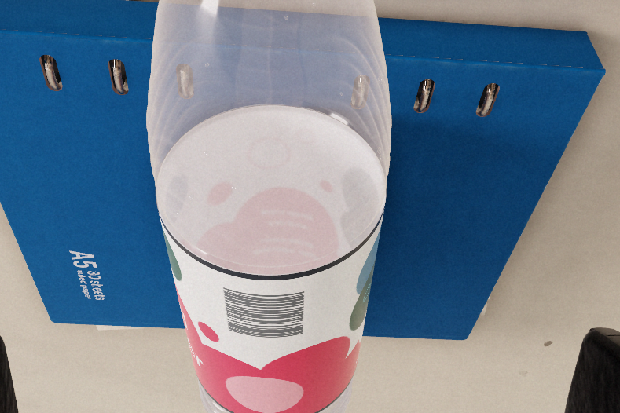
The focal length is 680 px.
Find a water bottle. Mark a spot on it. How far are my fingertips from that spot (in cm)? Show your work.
Where the fingertips would meet: at (294, 373), depth ≈ 12.5 cm
Water bottle: at (253, 122), depth ≈ 13.5 cm
Forward = object depth - fingertip depth = 13.5 - 12.5 = 1.0 cm
Right of the fingertips ≈ -0.8 cm
Down from the fingertips ≈ -4.8 cm
Total distance = √(forward² + right² + down²) = √(1.0² + (-0.8)² + (-4.8)²) = 5.0 cm
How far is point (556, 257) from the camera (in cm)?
29.1
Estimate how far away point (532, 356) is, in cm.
34.9
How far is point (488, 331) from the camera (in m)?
0.333
